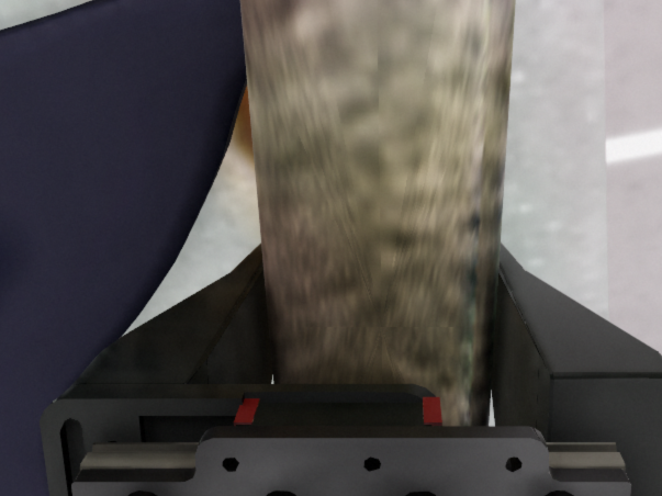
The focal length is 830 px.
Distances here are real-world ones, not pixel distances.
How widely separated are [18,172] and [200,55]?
0.063 meters

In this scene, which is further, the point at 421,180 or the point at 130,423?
the point at 421,180

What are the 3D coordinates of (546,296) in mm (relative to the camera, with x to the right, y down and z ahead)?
(43, 10, 163)

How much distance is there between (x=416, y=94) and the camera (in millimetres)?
153

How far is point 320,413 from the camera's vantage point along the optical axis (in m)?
0.127

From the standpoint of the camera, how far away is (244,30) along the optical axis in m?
0.152

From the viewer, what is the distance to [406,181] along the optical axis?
0.532 ft

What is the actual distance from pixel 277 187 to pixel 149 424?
5.3 centimetres

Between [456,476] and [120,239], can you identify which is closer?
[456,476]

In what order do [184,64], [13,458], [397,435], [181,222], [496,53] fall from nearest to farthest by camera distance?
[397,435] → [496,53] → [184,64] → [181,222] → [13,458]

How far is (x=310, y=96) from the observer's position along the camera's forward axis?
155mm

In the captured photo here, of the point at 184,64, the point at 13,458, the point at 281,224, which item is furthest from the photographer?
the point at 13,458

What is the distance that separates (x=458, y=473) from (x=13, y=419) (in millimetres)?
201

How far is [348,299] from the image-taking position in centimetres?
17.7

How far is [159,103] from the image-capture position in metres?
0.221

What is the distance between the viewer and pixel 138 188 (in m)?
0.234

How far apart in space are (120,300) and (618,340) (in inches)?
6.21

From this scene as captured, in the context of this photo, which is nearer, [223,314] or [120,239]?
[223,314]

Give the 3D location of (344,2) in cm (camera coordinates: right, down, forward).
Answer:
(0.2, -4.4, 14.6)

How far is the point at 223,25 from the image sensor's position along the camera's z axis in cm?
21.0

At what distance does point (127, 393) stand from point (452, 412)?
8.4cm

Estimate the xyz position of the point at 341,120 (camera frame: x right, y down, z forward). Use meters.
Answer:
(0.002, -0.024, 0.157)
